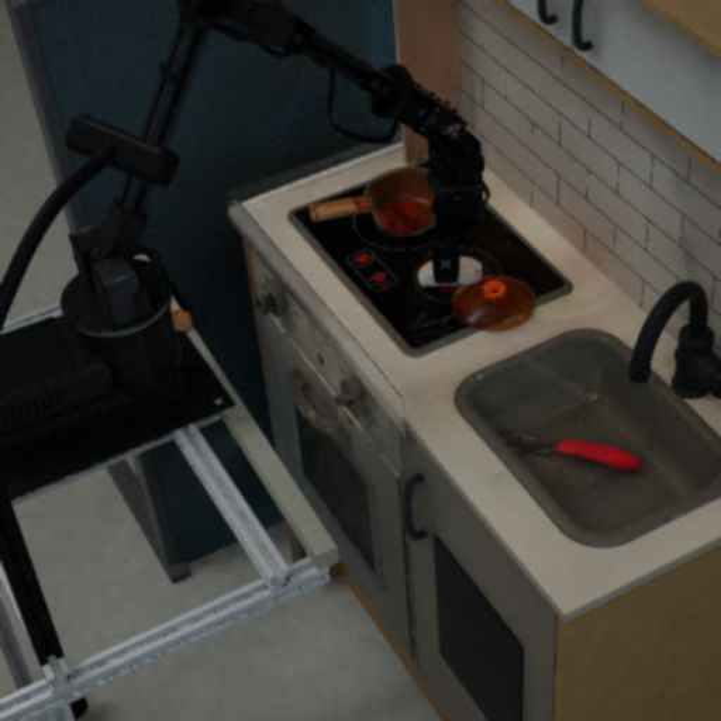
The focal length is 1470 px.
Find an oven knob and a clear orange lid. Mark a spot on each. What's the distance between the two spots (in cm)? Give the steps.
Oven knob: at (361, 406), depth ≈ 147.3 cm
Clear orange lid: at (494, 306), depth ≈ 146.2 cm
Difference in the image plane ≈ 16.6 cm
Depth difference = 147.3 - 146.2 = 1.1 cm
Distance = sqrt(difference in the image plane^2 + depth difference^2) = sqrt(16.6^2 + 1.1^2) = 16.6 cm
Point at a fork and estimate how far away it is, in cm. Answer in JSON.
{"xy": [603, 451], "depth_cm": 139.4}
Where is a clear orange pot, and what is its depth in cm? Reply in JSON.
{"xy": [404, 203], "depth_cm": 161.2}
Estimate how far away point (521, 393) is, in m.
1.442
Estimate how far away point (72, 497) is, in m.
2.207
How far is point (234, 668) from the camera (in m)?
1.961
